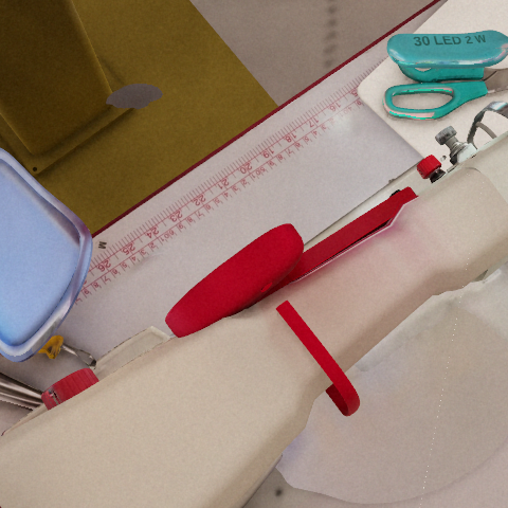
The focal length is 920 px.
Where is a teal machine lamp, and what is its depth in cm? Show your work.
Location: (491, 53)
Opposite edges: (456, 33), (458, 68)
Apparent size = sqrt((458 - 456)**2 + (68 - 33)**2) = 35 px
Physical size ~ 2.4 cm
Distance from the camera = focal length * physical size / apparent size = 920 * 2.4 / 35 = 63.1 cm
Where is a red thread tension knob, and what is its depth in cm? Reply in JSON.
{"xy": [425, 164], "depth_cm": 70.7}
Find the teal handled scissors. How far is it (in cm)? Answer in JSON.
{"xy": [460, 93], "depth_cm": 84.2}
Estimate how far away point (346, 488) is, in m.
0.772
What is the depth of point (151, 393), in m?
0.544
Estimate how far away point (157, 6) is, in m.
1.367
